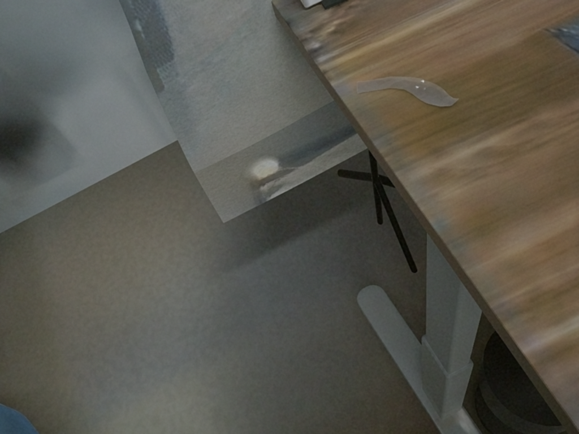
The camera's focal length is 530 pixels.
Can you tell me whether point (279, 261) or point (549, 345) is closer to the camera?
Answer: Point (549, 345)
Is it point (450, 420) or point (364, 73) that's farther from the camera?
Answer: Point (450, 420)
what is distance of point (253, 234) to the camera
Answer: Approx. 59.6 in
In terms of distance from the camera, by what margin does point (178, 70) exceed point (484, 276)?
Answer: Approx. 9.0 in
